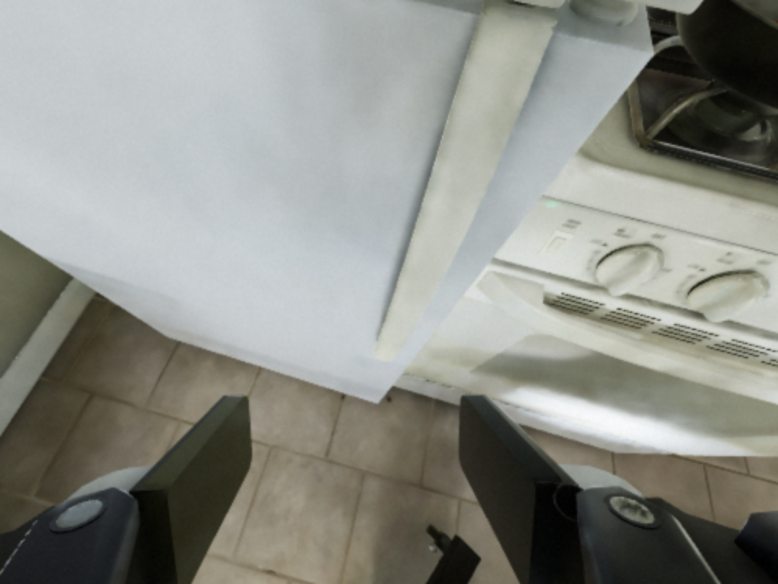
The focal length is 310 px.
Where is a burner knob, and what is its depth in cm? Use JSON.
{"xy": [710, 301], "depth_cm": 29.6}
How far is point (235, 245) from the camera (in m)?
0.33
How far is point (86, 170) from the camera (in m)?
0.28
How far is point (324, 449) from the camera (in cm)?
99.0
